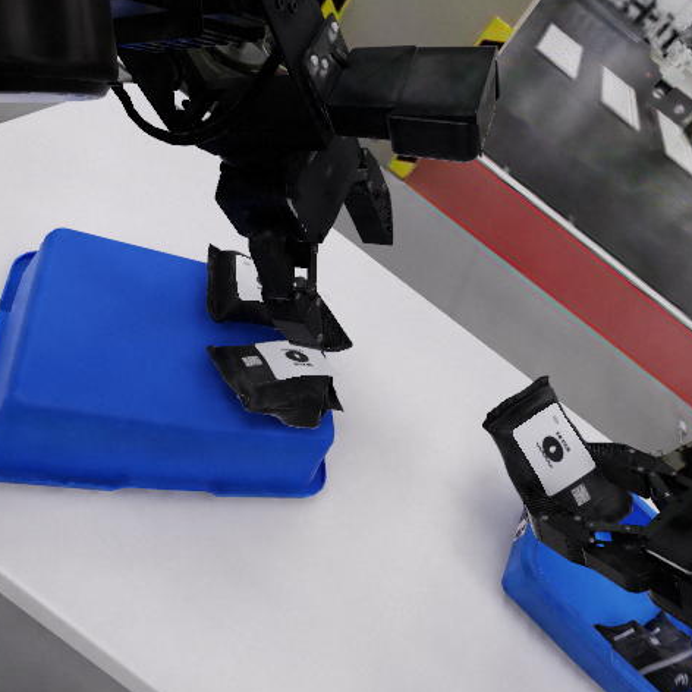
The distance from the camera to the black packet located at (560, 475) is 499mm.
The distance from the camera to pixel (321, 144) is 274mm.
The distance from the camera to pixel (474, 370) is 840mm.
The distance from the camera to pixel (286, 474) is 559mm.
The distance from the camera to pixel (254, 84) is 270mm.
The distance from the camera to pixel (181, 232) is 704mm.
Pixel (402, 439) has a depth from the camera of 693mm.
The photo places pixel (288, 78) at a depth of 294mm.
